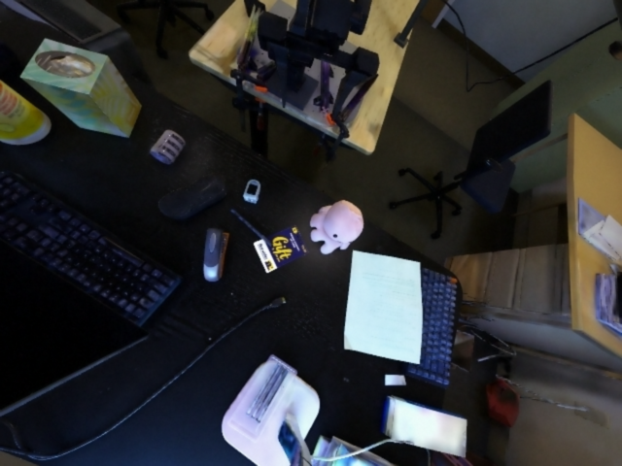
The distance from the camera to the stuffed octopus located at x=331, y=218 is 19.1 inches.
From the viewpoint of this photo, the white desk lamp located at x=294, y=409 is 17.3 inches away.
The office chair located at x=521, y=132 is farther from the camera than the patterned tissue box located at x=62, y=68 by 19.5 inches.
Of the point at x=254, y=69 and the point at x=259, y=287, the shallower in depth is the point at x=259, y=287.
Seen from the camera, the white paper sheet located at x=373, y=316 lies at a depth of 21.2 inches.
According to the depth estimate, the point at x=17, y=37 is 19.7 inches from the camera.
